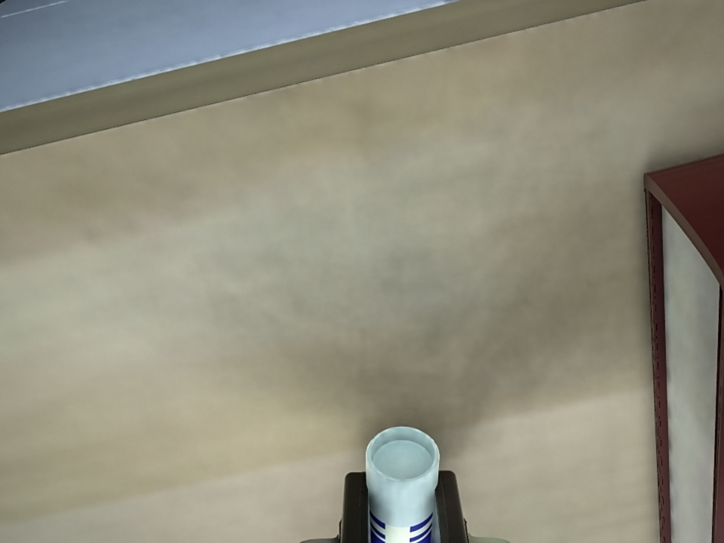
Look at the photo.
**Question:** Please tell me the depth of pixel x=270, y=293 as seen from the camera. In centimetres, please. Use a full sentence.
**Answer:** From the lens, pixel x=270, y=293 is about 17.5 cm away.

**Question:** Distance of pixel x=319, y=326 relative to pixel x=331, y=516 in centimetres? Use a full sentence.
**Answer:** Pixel x=331, y=516 and pixel x=319, y=326 sit about 7.6 cm from each other.

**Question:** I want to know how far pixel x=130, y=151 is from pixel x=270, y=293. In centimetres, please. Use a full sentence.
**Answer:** From pixel x=130, y=151 to pixel x=270, y=293 it is 4.7 cm.

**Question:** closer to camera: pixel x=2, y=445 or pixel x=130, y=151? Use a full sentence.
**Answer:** Of pixel x=2, y=445 and pixel x=130, y=151, nearest the camera position is pixel x=130, y=151.

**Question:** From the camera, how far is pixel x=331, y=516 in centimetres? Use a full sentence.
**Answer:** The camera is separated from pixel x=331, y=516 by 22.4 cm.

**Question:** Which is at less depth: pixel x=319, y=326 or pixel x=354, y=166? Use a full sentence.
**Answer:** Between pixel x=319, y=326 and pixel x=354, y=166, the one closer to the camera is pixel x=354, y=166.

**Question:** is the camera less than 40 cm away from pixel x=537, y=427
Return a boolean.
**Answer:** true

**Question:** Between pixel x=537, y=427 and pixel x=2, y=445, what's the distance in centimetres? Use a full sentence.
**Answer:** Between pixel x=537, y=427 and pixel x=2, y=445, the distance is 15.1 cm.

